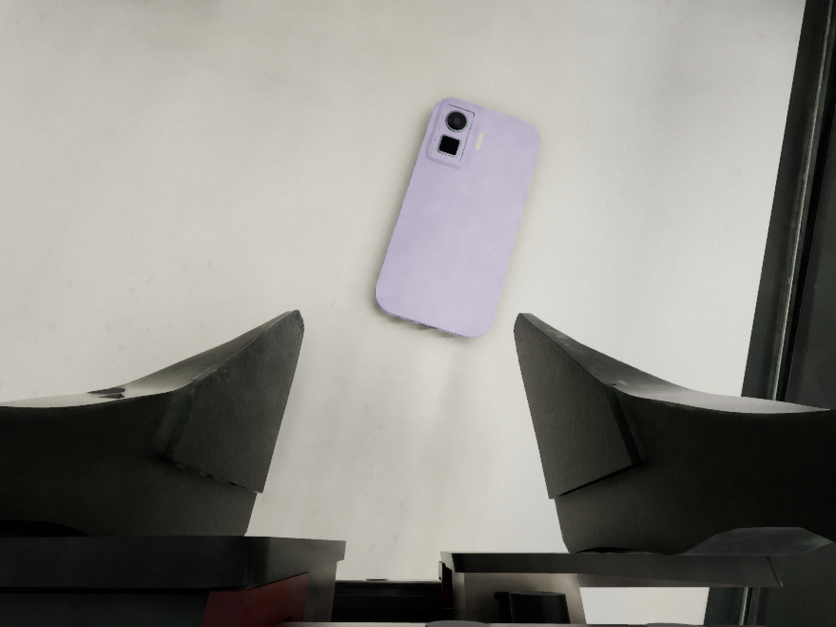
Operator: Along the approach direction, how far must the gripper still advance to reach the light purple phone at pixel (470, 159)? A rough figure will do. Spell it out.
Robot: five inches
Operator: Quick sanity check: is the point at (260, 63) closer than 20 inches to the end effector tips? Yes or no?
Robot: yes
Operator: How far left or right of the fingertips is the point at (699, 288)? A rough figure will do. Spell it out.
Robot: right by eight inches
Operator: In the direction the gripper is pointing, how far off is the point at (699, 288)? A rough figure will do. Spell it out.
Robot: three inches
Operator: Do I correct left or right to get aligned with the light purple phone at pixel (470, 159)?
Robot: right
